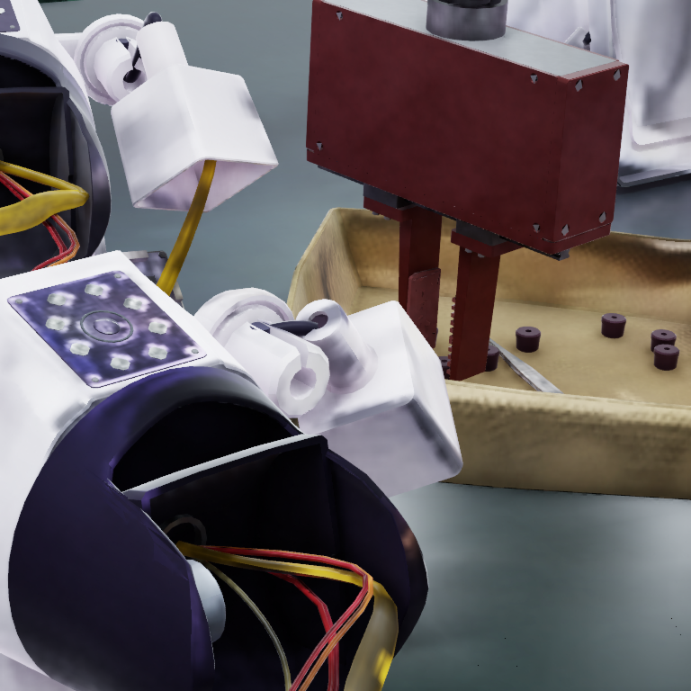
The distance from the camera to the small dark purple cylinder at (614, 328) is 121cm.
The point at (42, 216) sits 104cm from the camera.
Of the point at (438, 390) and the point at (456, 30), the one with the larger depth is the point at (456, 30).
